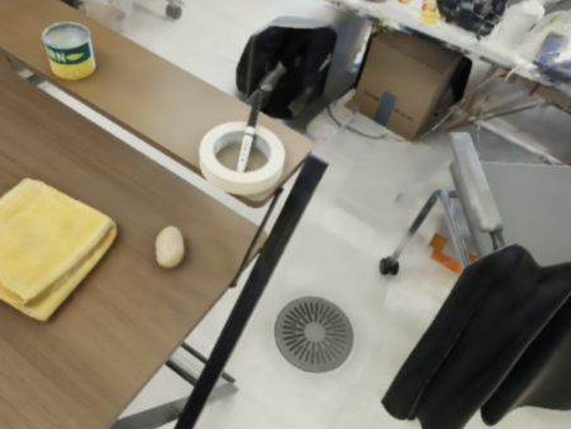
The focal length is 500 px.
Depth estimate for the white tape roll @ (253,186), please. Roughly 2.1 ft
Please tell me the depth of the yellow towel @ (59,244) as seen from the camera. Roughly 2.3 ft
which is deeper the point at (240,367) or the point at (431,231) The point at (431,231)
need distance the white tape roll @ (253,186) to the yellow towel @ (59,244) Roughly 1.0 ft
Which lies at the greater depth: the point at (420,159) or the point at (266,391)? The point at (420,159)
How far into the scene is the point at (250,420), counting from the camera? Roughly 4.3 ft
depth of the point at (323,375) Roughly 4.6 ft
